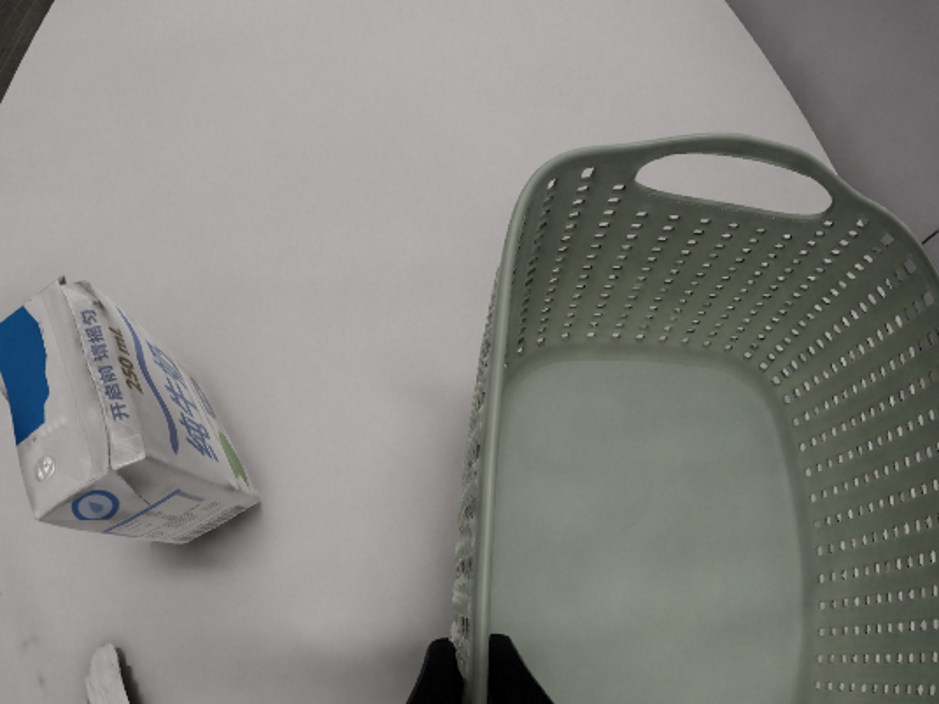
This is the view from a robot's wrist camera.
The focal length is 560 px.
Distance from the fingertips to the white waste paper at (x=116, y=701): 16.4cm.
